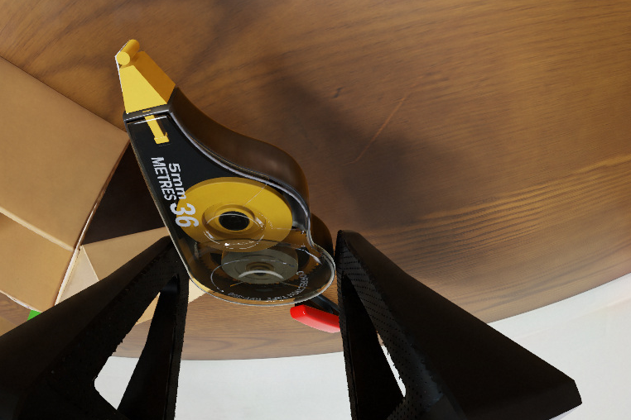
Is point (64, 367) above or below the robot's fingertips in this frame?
below

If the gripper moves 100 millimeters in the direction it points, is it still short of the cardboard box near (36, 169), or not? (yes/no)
no

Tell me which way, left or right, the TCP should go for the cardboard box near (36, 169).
left

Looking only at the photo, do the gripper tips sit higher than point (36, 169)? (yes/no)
no

